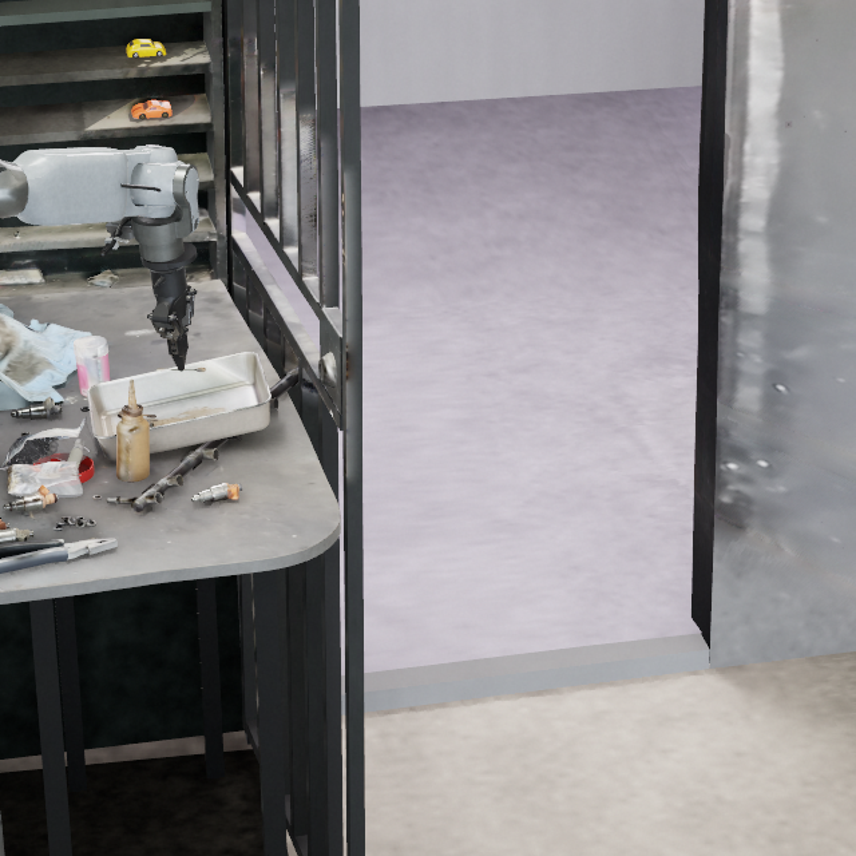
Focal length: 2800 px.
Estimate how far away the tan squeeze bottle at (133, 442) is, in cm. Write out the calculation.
True size ≈ 9.8 cm
Edge pixels: (133, 417), (133, 482)
Size in the image = 482 - 417 = 65 px
Distance from the camera = focal length × true size / size in the image = 2800 × 9.8 / 65 = 422.2 cm
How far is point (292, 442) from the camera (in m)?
4.159
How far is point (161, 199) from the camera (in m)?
3.835
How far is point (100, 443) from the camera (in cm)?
408.5
